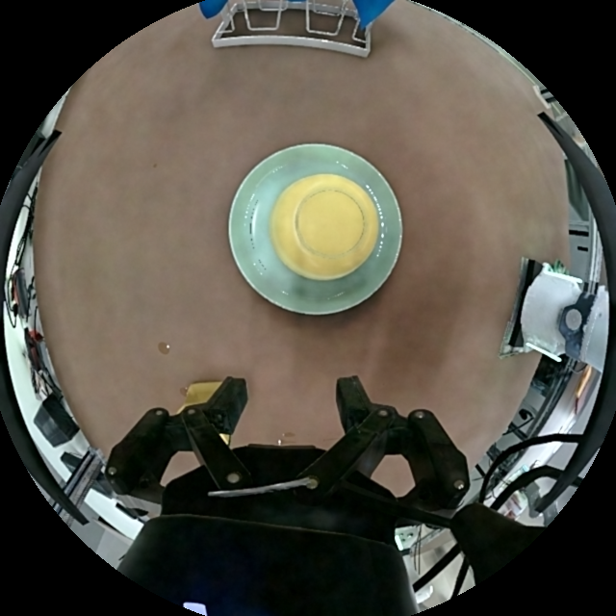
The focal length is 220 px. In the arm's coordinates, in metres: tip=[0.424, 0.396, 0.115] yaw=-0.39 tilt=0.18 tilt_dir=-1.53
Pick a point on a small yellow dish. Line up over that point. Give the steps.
Small yellow dish: at (334, 218)
Where the gripper would land: (290, 334)
Error right in the image ≈ 0.044 m
Error up in the image ≈ 0.128 m
Image right, in the arm's axes = (cos(yaw), sin(yaw)) = (cos(-0.39), sin(-0.39)) = (0.925, -0.380)
Image up, in the arm's axes = (-sin(yaw), cos(yaw)) = (0.380, 0.925)
Move = error right × image right + error up × image up = 0.044 × (0.925, -0.380) + 0.128 × (0.380, 0.925) = (0.089, 0.102) m
New position = tip + move = (0.424, 0.396) + (0.089, 0.102) = (0.513, 0.498) m
Length of the move = √(0.089² + 0.102²) = 0.135 m
Lined up before moving (within 0.02 m)? 0.135 ≥ 0.02, so no
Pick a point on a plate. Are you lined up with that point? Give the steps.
Plate: at (316, 162)
Where the gripper would land: (290, 334)
Error right in the image ≈ 0.034 m
Error up in the image ≈ 0.200 m
Image right, in the arm's axes = (cos(yaw), sin(yaw)) = (cos(-0.39), sin(-0.39)) = (0.925, -0.380)
Image up, in the arm's axes = (-sin(yaw), cos(yaw)) = (0.380, 0.925)
Move = error right × image right + error up × image up = 0.034 × (0.925, -0.380) + 0.200 × (0.380, 0.925) = (0.107, 0.172) m
New position = tip + move = (0.424, 0.396) + (0.107, 0.172) = (0.531, 0.568) m
Length of the move = √(0.107² + 0.172²) = 0.203 m
Lined up (within 0.02 m)? 0.203 ≥ 0.02, so no
